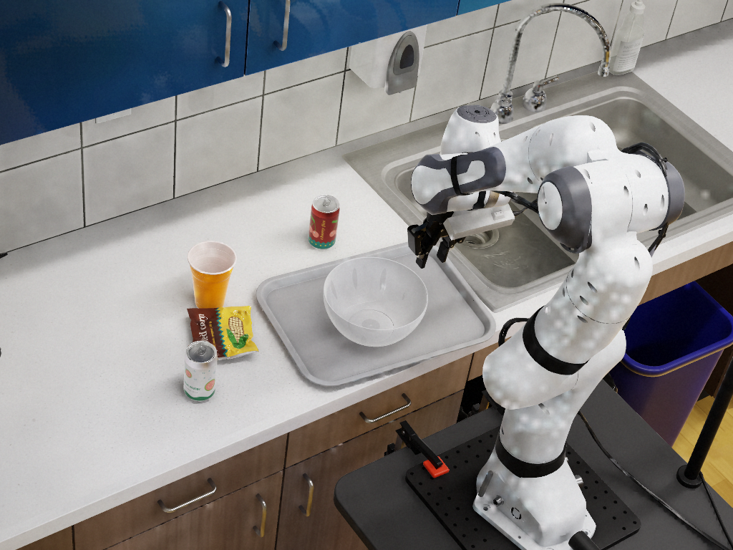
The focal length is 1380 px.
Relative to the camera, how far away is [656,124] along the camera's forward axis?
3.316 meters

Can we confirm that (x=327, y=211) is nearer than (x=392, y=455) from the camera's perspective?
No

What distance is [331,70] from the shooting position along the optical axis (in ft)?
9.526

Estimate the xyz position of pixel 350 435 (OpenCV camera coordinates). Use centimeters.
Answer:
(-3.1, 31.1, 269.1)

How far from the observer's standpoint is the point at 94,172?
2700 millimetres

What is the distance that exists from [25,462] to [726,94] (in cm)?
195.8

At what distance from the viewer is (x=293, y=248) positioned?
9.204ft

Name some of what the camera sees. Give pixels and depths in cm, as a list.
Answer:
- red soda can [330,212]: 273.9 cm
- wall dispenser [399,74]: 286.7 cm
- tap spout [603,36]: 297.8 cm
- clear soap pump bottle [633,25]: 330.4 cm
- translucent plastic bowl [389,302]: 269.6 cm
- corn chip bag [225,321]: 259.6 cm

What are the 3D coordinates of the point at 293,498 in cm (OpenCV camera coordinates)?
(-14.3, 43.8, 271.8)

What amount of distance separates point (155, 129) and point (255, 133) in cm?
24.9

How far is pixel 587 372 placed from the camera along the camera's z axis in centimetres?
217.0

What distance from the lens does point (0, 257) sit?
268.4 centimetres

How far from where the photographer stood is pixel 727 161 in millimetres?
3190

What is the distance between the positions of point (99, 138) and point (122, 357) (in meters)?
0.434

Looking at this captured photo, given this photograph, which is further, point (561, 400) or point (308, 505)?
point (308, 505)

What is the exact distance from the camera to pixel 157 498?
244.8 centimetres

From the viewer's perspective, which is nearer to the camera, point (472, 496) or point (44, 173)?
point (472, 496)

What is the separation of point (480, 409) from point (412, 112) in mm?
813
